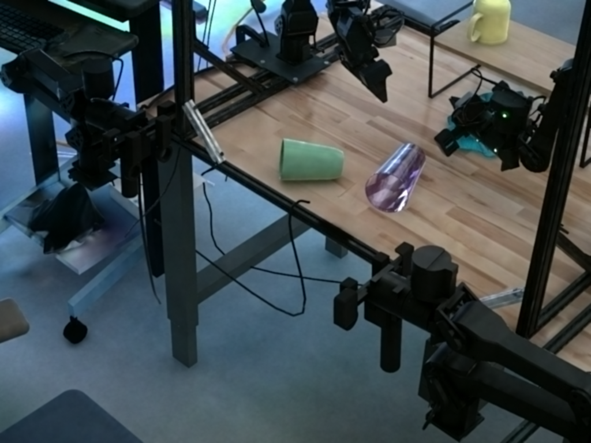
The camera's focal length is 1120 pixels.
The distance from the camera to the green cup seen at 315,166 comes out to 7.4 feet.
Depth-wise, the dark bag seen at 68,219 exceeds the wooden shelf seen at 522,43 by 2.2 feet.
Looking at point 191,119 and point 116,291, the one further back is point 116,291.
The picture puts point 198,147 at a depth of 7.8 feet.
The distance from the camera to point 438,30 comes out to 9.0 feet.
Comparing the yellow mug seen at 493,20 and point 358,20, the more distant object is the yellow mug seen at 493,20.
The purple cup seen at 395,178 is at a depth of 7.5 feet.
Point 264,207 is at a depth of 11.6 feet.
